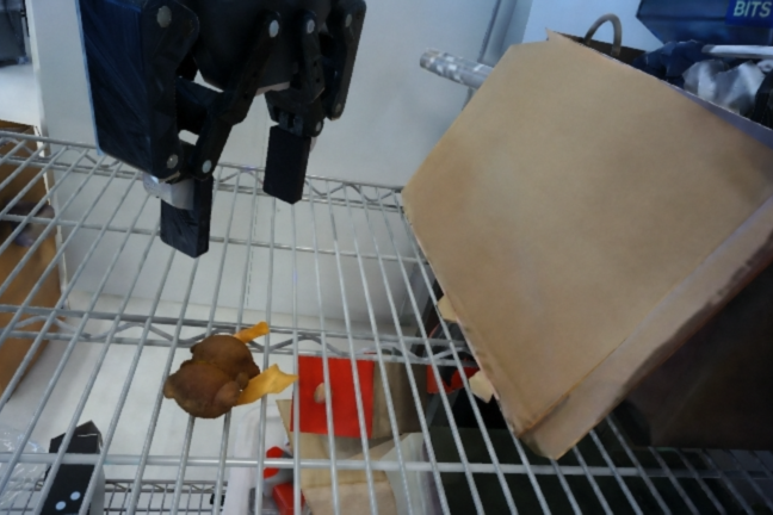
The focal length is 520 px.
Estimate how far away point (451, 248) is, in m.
0.47
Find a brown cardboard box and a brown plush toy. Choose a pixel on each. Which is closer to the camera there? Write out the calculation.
Brown cardboard box: at (634, 198), depth ≈ 32.8 cm
Brown plush toy: at (223, 380), depth ≈ 29.0 cm
Depths: 29.0 < 32.8
Closer to the camera: brown plush toy
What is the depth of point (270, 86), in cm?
21.8
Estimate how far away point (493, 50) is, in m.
1.13
